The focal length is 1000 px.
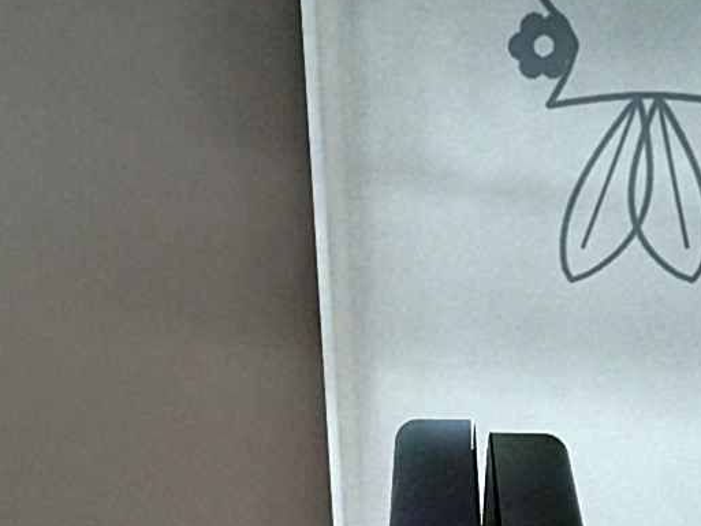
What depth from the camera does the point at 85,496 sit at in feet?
0.734

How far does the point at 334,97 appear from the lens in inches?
6.89

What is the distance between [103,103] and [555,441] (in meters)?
0.131

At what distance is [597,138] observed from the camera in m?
0.181

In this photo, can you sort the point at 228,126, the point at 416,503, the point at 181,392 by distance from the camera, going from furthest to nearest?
the point at 181,392, the point at 228,126, the point at 416,503

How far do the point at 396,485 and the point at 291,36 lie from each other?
12.0 cm

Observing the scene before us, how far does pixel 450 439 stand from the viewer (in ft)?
0.273

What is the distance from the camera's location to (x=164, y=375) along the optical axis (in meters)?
0.211

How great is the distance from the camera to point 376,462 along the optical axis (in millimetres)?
210

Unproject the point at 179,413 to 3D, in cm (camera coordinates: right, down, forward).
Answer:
(-3.6, 3.2, 21.4)

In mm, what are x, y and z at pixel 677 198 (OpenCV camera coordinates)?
(61, -12, 183)

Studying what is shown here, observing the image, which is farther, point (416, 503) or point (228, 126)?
point (228, 126)

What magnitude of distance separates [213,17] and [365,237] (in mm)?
47

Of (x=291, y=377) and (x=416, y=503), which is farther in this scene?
(x=291, y=377)

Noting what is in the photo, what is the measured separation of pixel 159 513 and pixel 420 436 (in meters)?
0.153

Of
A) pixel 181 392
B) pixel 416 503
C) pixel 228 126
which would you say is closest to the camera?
pixel 416 503

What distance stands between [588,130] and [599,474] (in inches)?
2.92

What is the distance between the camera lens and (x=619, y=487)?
20.7 cm

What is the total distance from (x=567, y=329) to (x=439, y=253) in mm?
30

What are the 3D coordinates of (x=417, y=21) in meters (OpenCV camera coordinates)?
(0.012, -0.041, 0.177)

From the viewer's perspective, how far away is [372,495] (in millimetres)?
212

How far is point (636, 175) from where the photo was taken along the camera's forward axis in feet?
0.598
